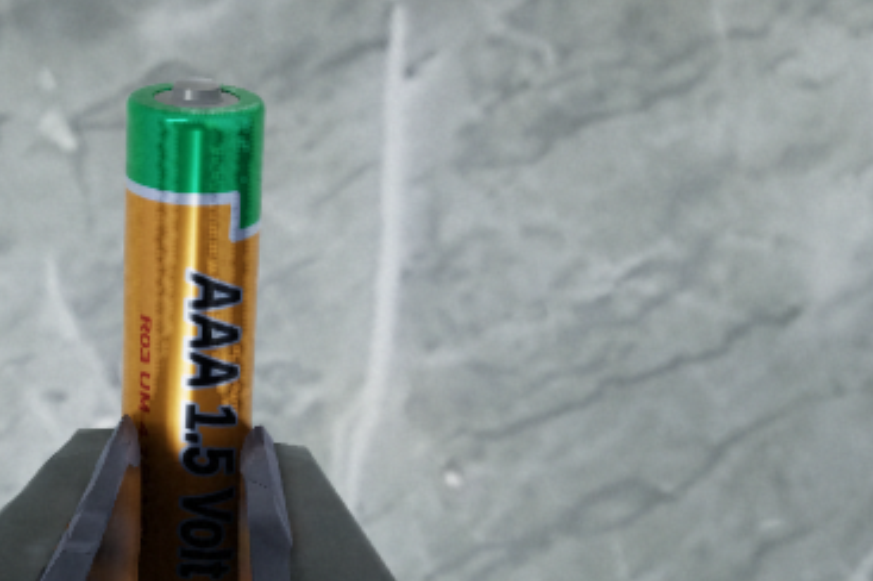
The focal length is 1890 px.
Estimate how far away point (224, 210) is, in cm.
13.6
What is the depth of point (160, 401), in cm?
14.2
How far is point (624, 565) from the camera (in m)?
0.230
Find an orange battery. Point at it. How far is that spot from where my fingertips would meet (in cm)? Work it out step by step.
Where the fingertips would meet: pixel (183, 410), depth ≈ 14.3 cm
Orange battery: pixel (170, 160), depth ≈ 13.4 cm
Ahead = object depth − fingertip depth = 13.4 − 14.3 = -0.9 cm
Right of the fingertips ≈ 0.0 cm
Down from the fingertips ≈ -1.8 cm
Total distance = √(ahead² + right² + down²) = √((-0.9)² + 0.0² + (-1.8)²) = 2.0 cm
